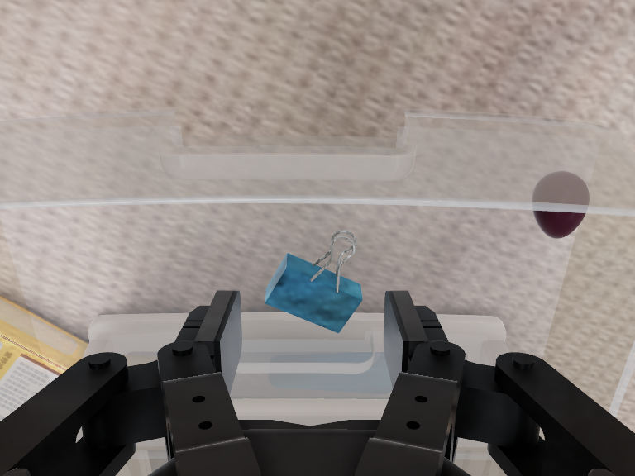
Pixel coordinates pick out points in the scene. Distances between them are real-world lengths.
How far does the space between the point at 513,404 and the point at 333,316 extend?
0.263ft

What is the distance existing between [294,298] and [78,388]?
3.36 inches

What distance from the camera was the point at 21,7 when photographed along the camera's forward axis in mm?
231

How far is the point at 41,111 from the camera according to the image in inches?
9.96

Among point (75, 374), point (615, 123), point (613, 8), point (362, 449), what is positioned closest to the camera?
point (362, 449)

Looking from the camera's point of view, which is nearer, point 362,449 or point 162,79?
point 362,449

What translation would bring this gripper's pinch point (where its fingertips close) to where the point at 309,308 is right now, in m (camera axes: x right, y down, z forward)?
(-0.001, -0.003, 0.017)

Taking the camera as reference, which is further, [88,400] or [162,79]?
[162,79]

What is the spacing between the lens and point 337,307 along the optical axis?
206 millimetres

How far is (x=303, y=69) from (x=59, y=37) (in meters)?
0.096

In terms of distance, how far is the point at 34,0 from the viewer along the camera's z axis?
23.0 cm

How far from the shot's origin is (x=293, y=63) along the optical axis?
24.3 centimetres

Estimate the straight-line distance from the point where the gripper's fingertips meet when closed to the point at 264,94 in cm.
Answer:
10.7

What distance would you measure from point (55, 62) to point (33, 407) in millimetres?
164

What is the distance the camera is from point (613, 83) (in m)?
0.249

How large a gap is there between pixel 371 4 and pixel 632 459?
181 mm

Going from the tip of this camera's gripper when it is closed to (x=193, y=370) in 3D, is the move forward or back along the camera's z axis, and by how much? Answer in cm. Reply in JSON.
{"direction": "back", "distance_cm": 5.0}

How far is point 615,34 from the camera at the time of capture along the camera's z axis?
0.238 metres

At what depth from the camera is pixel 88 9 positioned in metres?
0.232

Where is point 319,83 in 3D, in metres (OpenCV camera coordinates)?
(0.001, -0.063, 0.247)

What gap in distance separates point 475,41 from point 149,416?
184 mm

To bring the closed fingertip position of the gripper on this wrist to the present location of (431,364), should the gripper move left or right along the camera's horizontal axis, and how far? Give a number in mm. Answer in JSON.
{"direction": "right", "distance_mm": 28}

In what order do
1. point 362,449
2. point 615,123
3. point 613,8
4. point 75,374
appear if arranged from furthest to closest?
point 615,123 > point 613,8 > point 75,374 > point 362,449

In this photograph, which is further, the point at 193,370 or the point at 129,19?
the point at 129,19

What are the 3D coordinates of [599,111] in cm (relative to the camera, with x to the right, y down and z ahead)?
(11.8, -5.3, 25.5)

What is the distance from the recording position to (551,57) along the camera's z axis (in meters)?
0.243

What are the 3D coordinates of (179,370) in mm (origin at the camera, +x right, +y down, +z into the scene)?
(-32, 30, 139)
